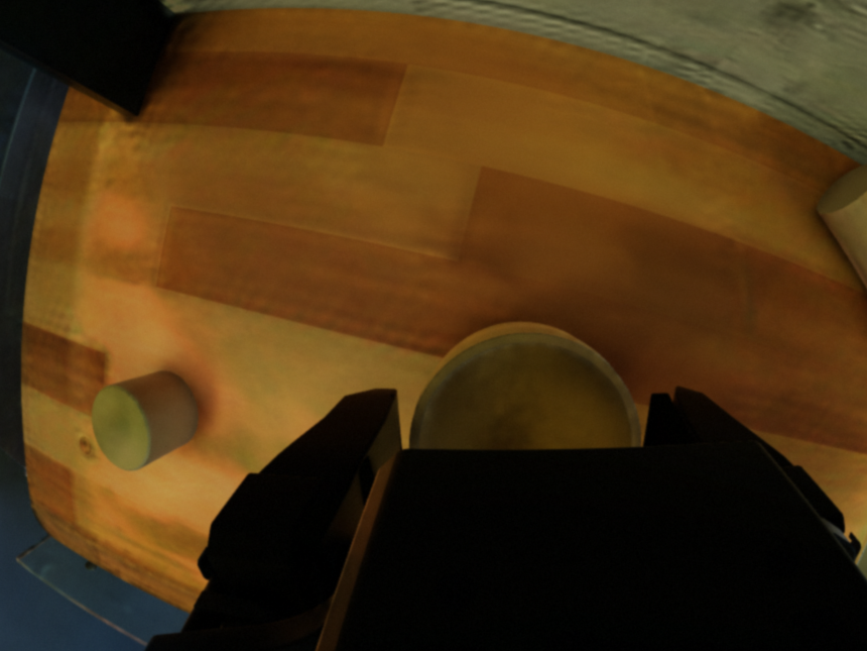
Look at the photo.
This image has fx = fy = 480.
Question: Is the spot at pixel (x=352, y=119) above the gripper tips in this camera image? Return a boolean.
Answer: true

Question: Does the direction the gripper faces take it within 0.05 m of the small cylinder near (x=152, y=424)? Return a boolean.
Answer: false

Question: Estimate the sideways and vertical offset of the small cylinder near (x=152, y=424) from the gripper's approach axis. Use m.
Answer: left 0.111 m, down 0.012 m

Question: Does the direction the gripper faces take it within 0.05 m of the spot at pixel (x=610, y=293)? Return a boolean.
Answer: true

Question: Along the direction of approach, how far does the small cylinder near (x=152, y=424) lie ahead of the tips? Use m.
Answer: 0.016 m

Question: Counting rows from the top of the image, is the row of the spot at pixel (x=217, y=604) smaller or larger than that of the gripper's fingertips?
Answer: larger

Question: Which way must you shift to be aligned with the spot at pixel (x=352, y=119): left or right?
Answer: left

